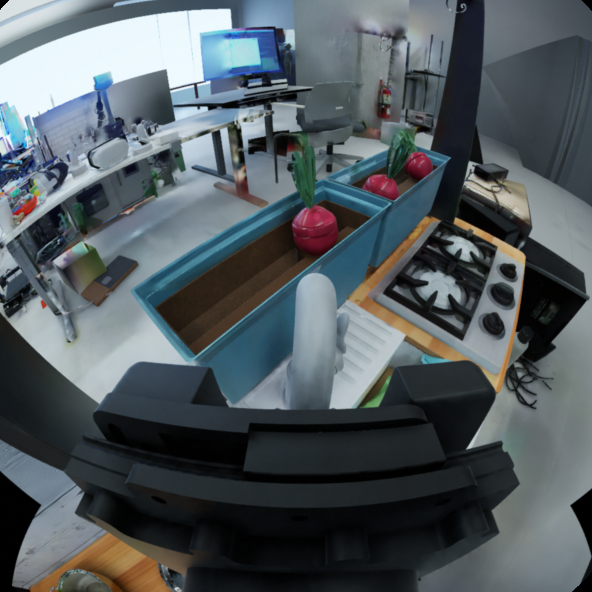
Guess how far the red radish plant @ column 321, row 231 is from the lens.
Approximately 11 inches.
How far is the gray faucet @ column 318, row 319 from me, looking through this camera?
Approximately 5 inches.
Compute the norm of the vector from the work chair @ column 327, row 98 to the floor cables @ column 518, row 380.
Approximately 72 inches.
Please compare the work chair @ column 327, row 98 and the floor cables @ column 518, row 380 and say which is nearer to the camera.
The floor cables.
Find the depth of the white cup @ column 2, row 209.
Approximately 23 inches.
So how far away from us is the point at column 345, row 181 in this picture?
Approximately 14 inches.
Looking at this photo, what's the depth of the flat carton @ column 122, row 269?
Approximately 52 inches.
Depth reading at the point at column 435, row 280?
Approximately 16 inches.
